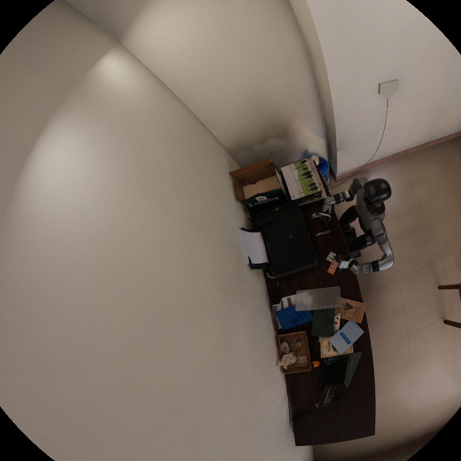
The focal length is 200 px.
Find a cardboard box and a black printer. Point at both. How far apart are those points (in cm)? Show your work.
Cardboard box: at (280, 197), depth ≈ 132.7 cm
Black printer: at (287, 244), depth ≈ 119.7 cm
Difference across the image ≈ 31.2 cm
Depth difference = 132.7 - 119.7 = 13.0 cm
Straight-line distance = sqrt(difference across the image^2 + depth difference^2) = sqrt(31.2^2 + 13.0^2) = 33.8 cm
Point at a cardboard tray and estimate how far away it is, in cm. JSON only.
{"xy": [301, 350], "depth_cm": 110.3}
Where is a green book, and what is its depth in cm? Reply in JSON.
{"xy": [326, 320], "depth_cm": 106.4}
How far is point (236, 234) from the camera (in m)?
1.165
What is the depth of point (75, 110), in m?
0.380
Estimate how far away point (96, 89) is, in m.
0.464
